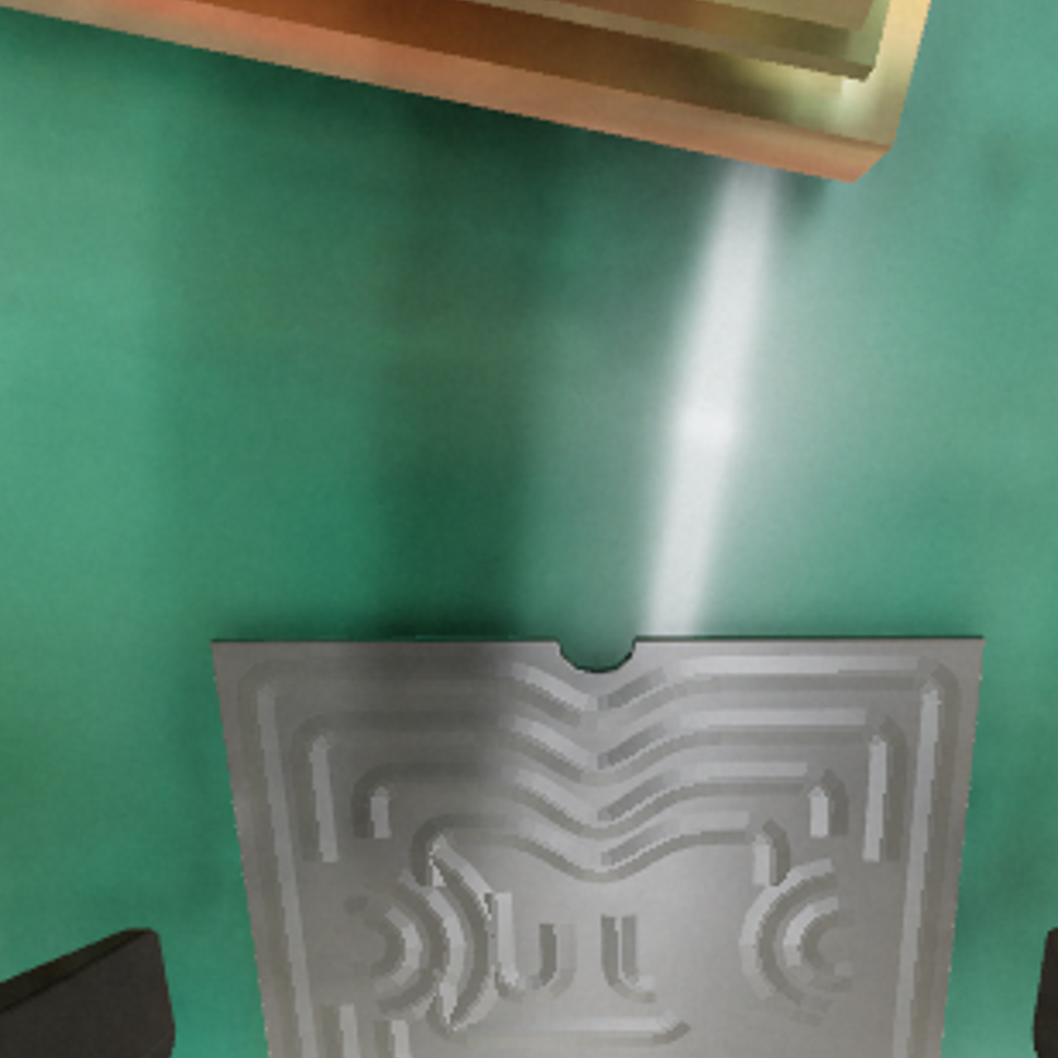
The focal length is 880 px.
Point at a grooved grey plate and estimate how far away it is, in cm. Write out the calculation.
Position in the image: (661, 863)
Opposite edges: (247, 903), (958, 903)
Span in the image = 958 - 247 = 711 px
Actual span: about 8.0 cm
Depth = focal length * actual span / span in the image = 880 * 8.0 / 711 = 9.9 cm
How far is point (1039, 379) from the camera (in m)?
0.085
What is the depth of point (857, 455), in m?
0.087
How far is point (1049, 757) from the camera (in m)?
0.097
